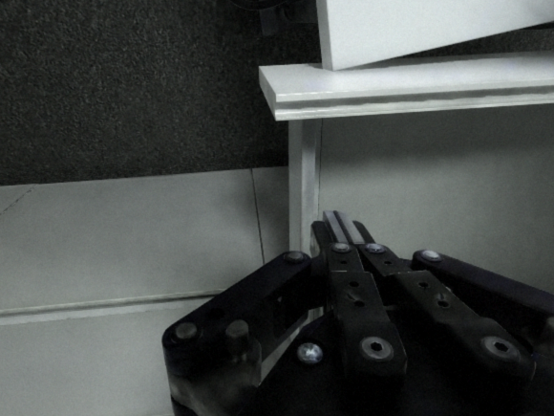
Input: What is the distance between the camera and point (251, 251) in inches?
Output: 24.3 inches.
Input: If I drew a straight line from point (69, 383) to point (435, 261), how long would it be in inches?
Output: 17.9 inches.
Input: how far point (251, 251) from point (495, 198)
(Unit: inches)
Output: 15.1 inches.
Input: Who's closer to the camera, point (495, 198) or point (435, 261)?
Output: Point (435, 261).
Input: Looking at this photo, what's the depth of point (433, 231) in inches?
Output: 17.6 inches.
Input: Which one is less deep in the scene, point (183, 121) or point (69, 383)?
Output: Point (69, 383).
